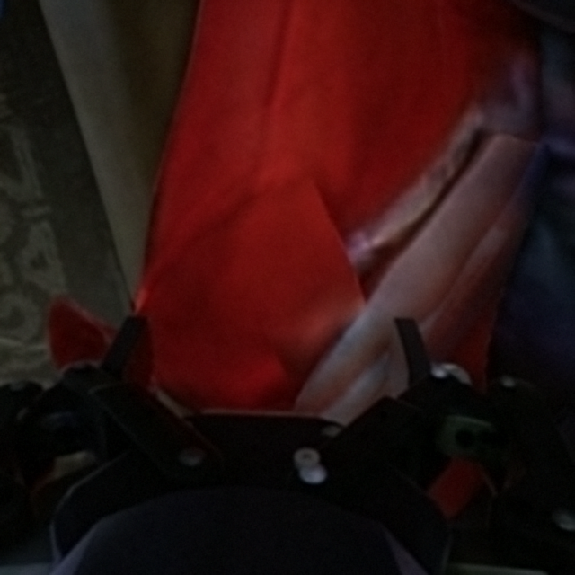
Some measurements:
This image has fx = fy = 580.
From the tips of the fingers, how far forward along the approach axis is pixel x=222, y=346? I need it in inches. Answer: 0.5 in.
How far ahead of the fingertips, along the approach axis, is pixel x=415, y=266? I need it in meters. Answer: 0.006 m.
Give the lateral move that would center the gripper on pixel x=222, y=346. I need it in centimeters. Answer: Left by 2.1 cm.
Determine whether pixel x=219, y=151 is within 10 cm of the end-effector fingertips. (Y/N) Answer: Y.
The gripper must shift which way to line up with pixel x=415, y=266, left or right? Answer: Right.
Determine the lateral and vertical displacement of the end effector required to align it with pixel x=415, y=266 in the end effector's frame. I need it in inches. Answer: Right by 2.1 in, then up by 1.0 in.
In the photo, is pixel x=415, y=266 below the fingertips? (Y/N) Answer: N.
